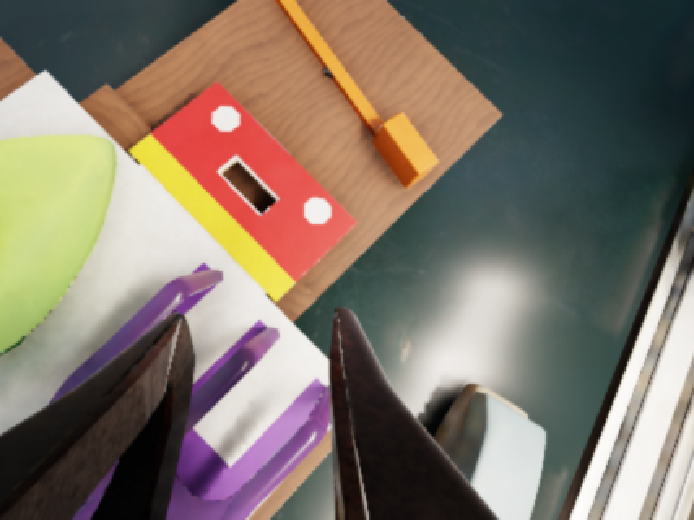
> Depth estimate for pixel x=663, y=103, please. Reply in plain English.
Estimated at 34.0 cm.
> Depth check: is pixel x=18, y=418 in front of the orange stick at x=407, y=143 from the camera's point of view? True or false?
true
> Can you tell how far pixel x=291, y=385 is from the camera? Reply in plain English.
Around 16.7 cm.
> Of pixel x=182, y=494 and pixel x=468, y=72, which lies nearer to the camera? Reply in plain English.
Looks like pixel x=182, y=494.
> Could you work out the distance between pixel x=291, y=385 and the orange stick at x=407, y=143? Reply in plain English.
About 11.2 cm apart.
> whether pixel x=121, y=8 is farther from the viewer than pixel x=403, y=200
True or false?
true
